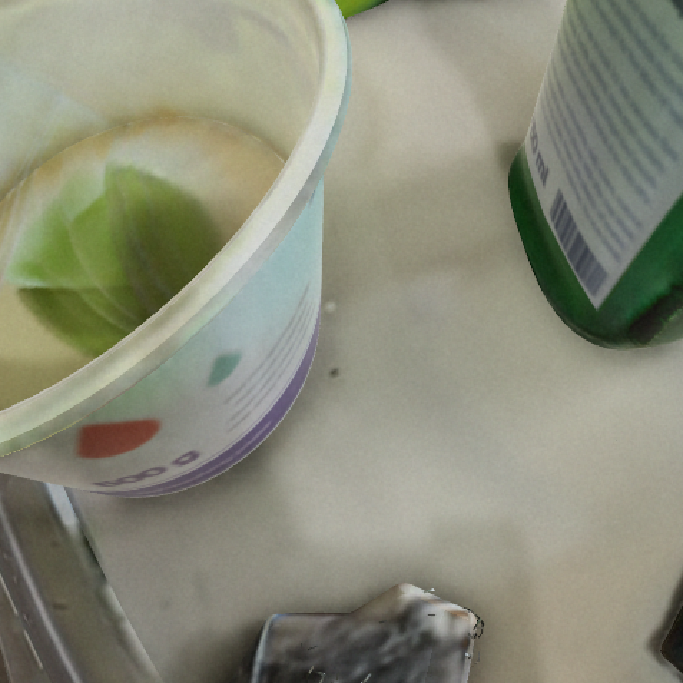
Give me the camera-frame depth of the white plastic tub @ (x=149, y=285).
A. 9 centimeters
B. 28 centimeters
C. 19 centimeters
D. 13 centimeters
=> D
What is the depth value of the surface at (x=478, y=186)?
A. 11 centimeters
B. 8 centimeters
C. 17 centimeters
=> C
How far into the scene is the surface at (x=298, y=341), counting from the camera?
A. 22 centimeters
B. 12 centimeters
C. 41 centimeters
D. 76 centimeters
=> B
